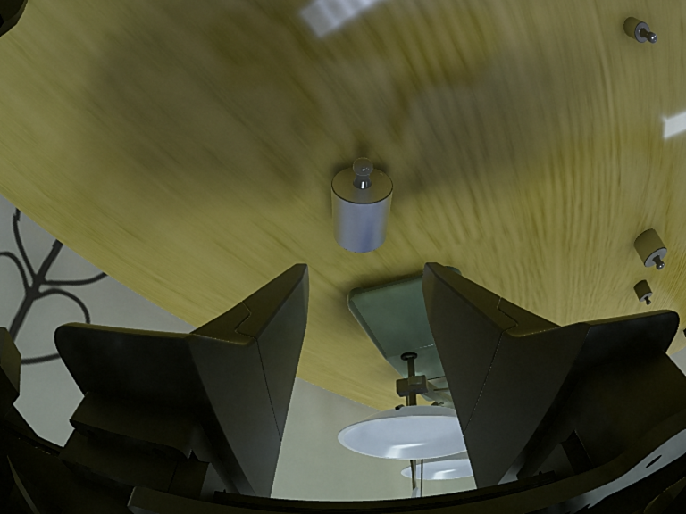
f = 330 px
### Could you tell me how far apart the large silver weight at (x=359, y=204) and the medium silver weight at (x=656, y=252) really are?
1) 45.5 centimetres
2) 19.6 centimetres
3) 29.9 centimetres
2

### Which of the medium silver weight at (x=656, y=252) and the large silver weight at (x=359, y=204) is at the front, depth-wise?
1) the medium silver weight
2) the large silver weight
2

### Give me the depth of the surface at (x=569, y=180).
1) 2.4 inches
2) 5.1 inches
2

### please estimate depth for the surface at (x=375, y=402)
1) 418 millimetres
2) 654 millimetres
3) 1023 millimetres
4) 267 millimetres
1

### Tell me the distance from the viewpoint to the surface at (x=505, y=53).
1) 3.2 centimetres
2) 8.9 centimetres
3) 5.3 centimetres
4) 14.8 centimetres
2

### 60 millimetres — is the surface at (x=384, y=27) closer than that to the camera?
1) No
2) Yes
1

